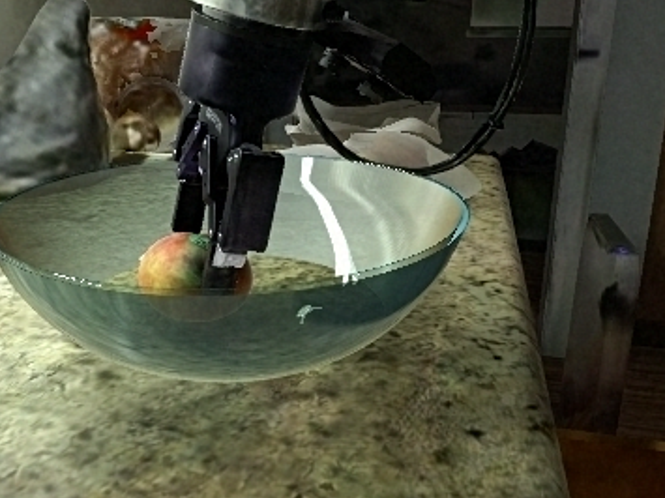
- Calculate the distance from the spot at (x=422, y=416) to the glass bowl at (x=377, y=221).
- about 6.7 inches
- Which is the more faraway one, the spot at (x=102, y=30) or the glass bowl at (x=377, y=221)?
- the spot at (x=102, y=30)
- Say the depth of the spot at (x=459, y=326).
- about 21.5 inches
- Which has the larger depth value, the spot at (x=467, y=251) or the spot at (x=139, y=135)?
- the spot at (x=139, y=135)
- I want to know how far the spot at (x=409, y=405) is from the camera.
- about 17.3 inches
